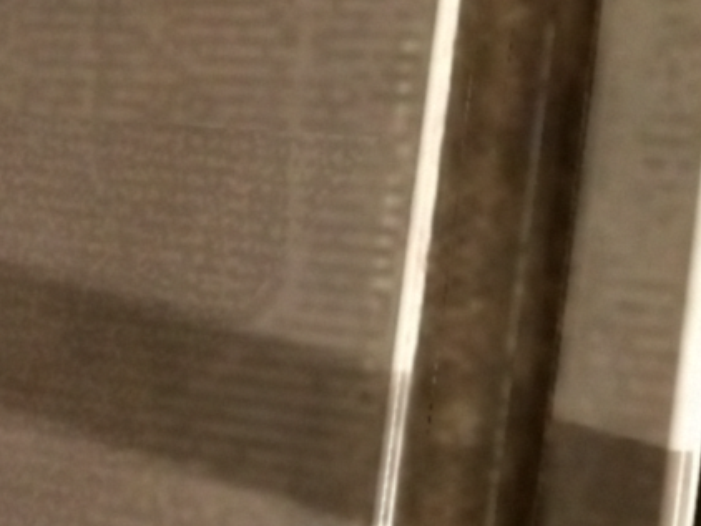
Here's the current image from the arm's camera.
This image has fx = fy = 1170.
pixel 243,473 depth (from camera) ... 18.4 centimetres
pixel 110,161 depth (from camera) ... 20.0 centimetres
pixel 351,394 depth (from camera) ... 17.9 centimetres
